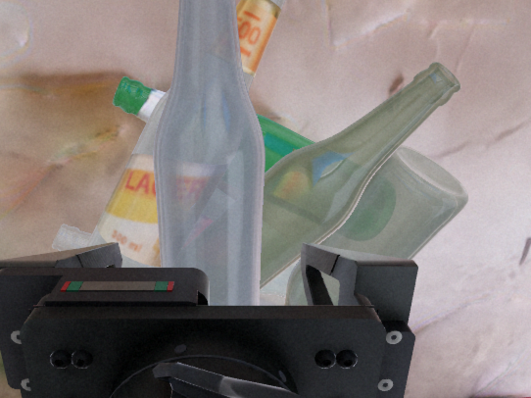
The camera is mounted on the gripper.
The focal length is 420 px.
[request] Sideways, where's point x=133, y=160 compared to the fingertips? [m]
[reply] 0.060 m to the left
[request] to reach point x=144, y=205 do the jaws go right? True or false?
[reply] false
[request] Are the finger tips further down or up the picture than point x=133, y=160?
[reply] down
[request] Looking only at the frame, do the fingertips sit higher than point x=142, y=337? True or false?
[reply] true
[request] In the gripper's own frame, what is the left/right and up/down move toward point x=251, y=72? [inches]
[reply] 1.1 in to the right / 3.3 in up
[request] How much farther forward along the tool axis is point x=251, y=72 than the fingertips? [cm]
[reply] 12.2 cm
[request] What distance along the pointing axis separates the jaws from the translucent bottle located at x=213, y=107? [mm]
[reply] 41 mm
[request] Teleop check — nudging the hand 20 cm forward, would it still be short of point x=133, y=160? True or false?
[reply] false
